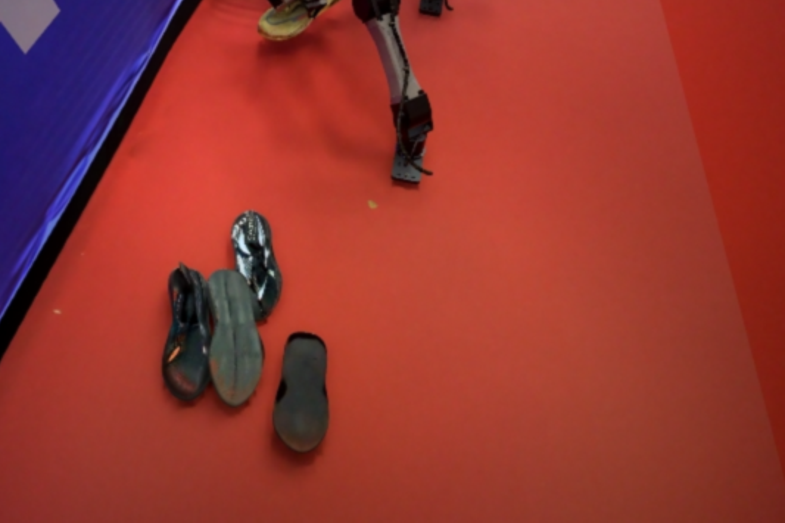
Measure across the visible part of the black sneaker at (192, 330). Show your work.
Real size ~ 7.4 cm
Endpoints: (169, 330), (210, 331)
Size in the image = sqrt((210 - 169)**2 + (331 - 330)**2) = 41 px
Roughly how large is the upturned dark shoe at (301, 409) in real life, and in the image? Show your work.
Real size ~ 22.6 cm
Endpoints: (301, 331), (301, 453)
Size in the image = 453 - 331 = 122 px
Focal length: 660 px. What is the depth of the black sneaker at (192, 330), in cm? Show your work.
Depth = focal length * real size / size in the image = 660 * 7.4 / 41 = 119.1 cm
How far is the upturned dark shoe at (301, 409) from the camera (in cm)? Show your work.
Depth = focal length * real size / size in the image = 660 * 22.6 / 122 = 122.3 cm
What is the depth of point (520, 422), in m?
1.219
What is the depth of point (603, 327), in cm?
137.3
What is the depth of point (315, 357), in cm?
120.8
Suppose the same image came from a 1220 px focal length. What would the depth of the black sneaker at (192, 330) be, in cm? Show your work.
Depth = focal length * real size / size in the image = 1220 * 7.4 / 41 = 220.2 cm
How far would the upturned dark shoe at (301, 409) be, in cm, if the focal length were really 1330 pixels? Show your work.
Depth = focal length * real size / size in the image = 1330 * 22.6 / 122 = 246.4 cm
